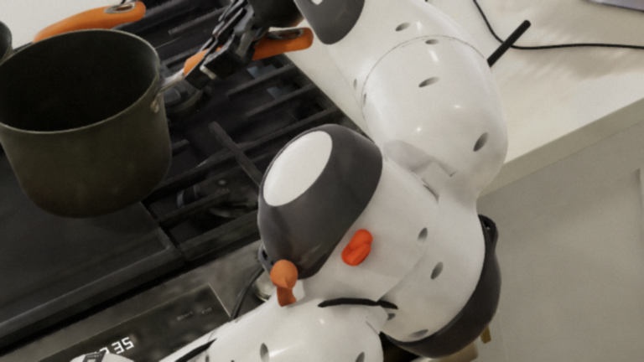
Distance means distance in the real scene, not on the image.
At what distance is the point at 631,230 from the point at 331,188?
1.012 meters

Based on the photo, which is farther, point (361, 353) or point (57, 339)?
point (57, 339)

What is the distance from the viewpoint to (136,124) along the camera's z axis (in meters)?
2.040

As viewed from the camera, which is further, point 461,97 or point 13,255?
point 13,255

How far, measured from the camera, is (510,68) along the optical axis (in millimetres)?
2334

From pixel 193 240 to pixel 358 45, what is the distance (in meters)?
0.566

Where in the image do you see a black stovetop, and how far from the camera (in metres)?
(222, 236), 2.133 metres

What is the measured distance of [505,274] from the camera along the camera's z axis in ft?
7.631

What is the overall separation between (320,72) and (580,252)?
0.379 metres

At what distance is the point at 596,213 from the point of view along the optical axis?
2.348 meters

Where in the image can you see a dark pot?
(91,113)

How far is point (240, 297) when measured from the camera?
1521 mm

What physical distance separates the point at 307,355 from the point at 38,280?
737 mm

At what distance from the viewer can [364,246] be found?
57.19 inches

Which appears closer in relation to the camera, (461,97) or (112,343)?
(461,97)

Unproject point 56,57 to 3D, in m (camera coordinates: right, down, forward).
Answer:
(-0.288, -0.134, 2.163)

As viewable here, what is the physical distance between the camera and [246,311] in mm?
2079

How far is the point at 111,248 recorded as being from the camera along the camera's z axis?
215.0cm

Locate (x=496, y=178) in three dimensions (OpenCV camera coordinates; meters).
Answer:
(0.192, -0.003, 2.190)
